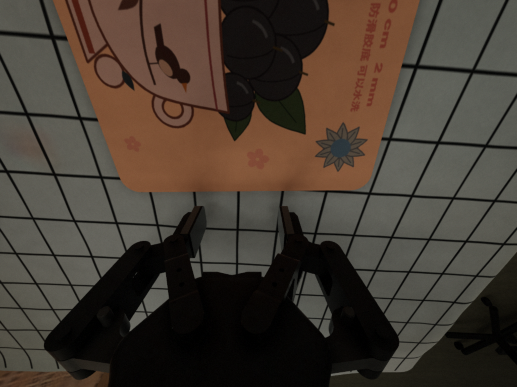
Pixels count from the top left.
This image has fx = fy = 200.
With depth held fixed, what translation aligns the gripper with the point at (46, 230) in centimeters? -> left 19.1 cm; down 2.8 cm
If we only count the gripper's forward direction, how far is the point at (436, 312) from the fingertips in centimeters? -> 1.6 cm
gripper pushed 3 cm where it points... still short of the point at (85, 4)? Yes or no? -> no
How far left or right of the fingertips is the point at (85, 4) in centimeters? -> left 8.4 cm
left/right + up/down from the tool axis to the point at (436, 312)
Use centimeters. -> right 24.2 cm; down 16.1 cm
